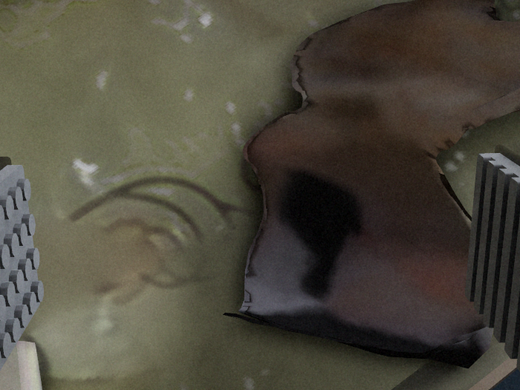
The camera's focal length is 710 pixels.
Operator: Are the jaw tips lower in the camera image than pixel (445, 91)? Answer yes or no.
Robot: Yes.
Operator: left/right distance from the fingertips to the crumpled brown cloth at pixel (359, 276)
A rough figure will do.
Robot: 3 centimeters to the right.
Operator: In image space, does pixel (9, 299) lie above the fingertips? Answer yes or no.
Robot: No.
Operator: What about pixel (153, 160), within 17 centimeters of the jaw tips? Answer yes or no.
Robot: Yes.
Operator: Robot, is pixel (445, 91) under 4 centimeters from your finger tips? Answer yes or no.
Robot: No.
